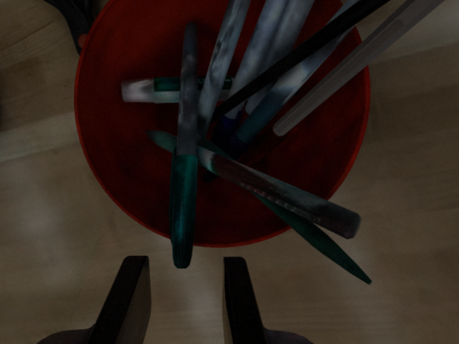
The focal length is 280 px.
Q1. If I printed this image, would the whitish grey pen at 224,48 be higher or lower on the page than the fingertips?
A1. Higher

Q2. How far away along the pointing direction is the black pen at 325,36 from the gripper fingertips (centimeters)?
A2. 3.3 cm

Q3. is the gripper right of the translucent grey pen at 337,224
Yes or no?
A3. No

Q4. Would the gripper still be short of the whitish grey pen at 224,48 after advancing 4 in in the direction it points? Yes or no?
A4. No

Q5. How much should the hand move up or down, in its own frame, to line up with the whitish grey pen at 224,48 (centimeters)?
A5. 8.0 cm up

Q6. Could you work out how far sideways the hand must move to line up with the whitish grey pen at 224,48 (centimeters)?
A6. 1.6 cm right

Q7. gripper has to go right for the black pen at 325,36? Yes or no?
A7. Yes

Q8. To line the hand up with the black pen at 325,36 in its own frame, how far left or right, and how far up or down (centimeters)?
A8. 5.3 cm right, then 8.1 cm up

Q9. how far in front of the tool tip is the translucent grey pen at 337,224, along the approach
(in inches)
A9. 0.6 in

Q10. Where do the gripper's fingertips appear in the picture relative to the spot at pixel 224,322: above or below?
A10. Above

